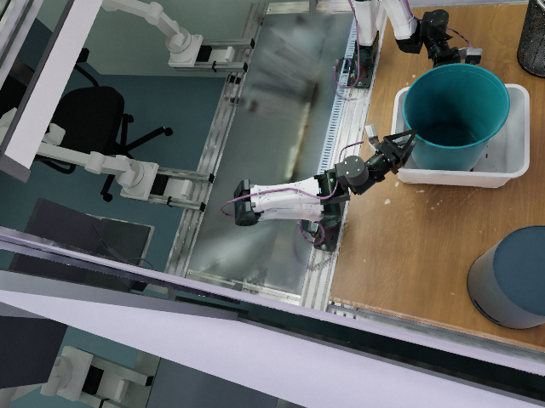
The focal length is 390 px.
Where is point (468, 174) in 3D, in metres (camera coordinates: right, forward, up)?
(0.523, 1.041, 0.078)

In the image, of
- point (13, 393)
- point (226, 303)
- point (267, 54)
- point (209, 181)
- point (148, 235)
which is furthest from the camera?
point (226, 303)

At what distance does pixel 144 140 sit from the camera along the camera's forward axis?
2542mm

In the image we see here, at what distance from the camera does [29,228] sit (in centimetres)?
74.6

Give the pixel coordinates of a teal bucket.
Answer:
(453,94)

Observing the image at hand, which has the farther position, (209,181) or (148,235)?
(209,181)

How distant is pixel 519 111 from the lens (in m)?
1.092

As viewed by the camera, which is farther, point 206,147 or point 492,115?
point 206,147

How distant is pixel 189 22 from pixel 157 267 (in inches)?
55.84

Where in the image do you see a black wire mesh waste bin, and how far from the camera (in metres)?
(524, 24), 1.143 metres

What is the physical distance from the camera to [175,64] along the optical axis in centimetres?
167.5

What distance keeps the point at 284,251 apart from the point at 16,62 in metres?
0.941

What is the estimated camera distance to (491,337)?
1048mm

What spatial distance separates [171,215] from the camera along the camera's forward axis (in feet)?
7.912

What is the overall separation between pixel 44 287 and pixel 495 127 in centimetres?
108.0

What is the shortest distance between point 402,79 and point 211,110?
4.889 ft

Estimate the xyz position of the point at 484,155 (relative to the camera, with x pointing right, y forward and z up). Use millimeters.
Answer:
(645, 1186, 149)

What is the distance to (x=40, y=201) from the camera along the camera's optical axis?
2.491ft

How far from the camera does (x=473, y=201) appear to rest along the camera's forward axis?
1.174 metres
